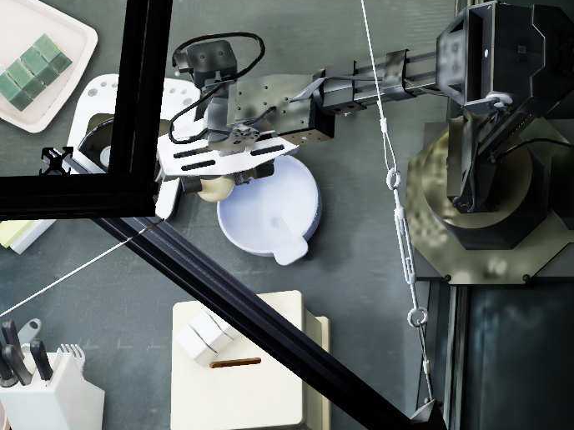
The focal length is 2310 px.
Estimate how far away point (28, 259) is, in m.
2.76
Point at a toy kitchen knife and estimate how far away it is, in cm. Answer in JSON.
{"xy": [19, 369], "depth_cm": 253.8}
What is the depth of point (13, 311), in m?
2.75
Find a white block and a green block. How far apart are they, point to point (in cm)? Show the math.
White block: pixel (206, 327), depth ≈ 249.3 cm
Green block: pixel (34, 55), depth ≈ 280.5 cm
Gap in the image plane ≈ 38.6 cm
Depth gap = 280.5 − 249.3 = 31.2 cm
Total distance = √(gap in the image plane² + depth gap²) = √(38.6² + 31.2²) = 49.6 cm
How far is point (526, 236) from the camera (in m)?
2.54
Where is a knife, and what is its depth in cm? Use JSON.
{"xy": [47, 371], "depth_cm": 253.4}
